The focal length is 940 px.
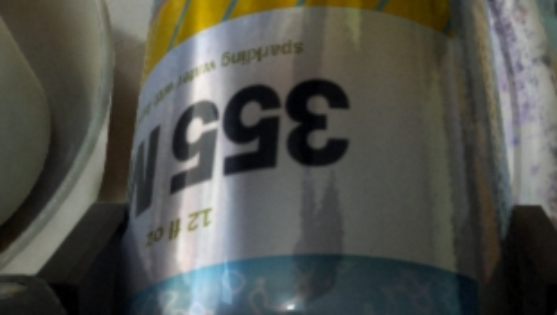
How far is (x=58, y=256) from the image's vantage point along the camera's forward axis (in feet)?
0.45

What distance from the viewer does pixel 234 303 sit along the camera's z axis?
0.399ft

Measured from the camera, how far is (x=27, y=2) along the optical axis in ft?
0.99

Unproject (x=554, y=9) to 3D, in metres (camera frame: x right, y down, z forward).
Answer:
(0.101, -0.054, 0.341)

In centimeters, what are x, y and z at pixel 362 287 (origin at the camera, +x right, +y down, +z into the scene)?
(1.1, 1.7, 12.1)

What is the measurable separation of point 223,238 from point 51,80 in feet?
0.64

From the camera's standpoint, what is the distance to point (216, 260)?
0.13 m

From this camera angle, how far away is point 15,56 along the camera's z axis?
275mm

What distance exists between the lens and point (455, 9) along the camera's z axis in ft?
0.51

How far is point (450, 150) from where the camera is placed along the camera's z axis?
138mm

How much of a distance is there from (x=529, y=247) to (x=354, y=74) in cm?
3.7

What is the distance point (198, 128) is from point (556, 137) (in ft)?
0.43

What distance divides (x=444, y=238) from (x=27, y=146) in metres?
0.18

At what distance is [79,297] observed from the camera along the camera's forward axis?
12.9cm

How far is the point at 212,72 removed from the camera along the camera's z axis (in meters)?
0.14

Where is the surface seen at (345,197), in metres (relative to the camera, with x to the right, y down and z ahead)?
(0.009, 0.005, 0.128)
